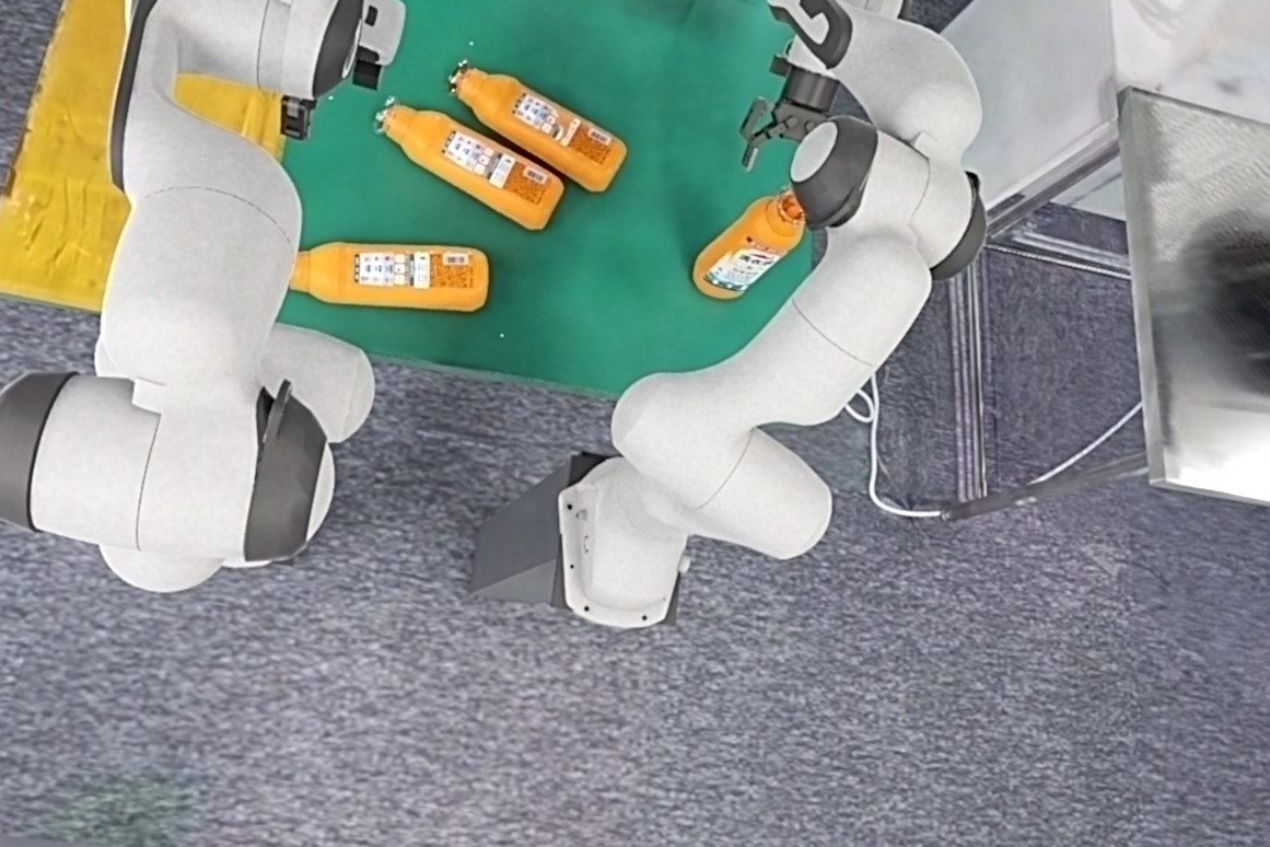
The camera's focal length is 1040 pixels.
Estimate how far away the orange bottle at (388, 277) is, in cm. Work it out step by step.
Actual size: about 8.5 cm
Edges: (387, 305), (391, 245)
Size in the image = sqrt((391 - 387)^2 + (305 - 245)^2) = 60 px
Distance from the camera = focal length * actual size / size in the image = 1040 * 8.5 / 60 = 147.3 cm
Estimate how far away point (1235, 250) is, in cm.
194.3
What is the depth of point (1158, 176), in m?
1.95
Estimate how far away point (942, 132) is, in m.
1.03
